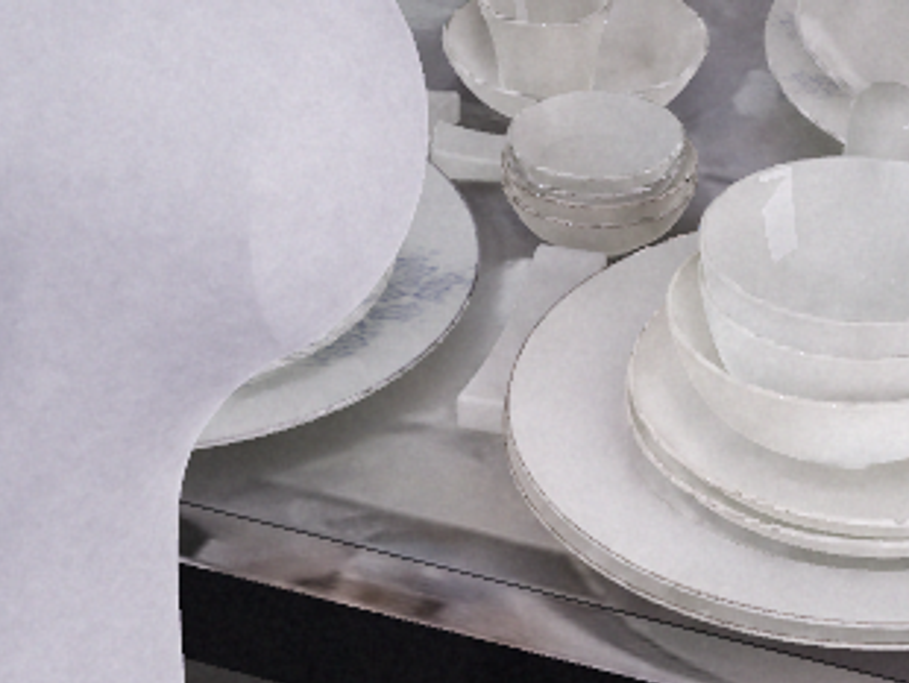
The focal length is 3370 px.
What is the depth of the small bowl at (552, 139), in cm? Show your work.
True span ≈ 7.2 cm
Edge pixels: (508, 142), (683, 142)
Span in pixels = 683 - 508 = 175 px
Depth = focal length · true span / span in pixels = 3370 · 7.2 / 175 = 138.7 cm
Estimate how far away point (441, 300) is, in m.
1.32
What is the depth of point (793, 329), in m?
1.16
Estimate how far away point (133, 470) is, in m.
0.80
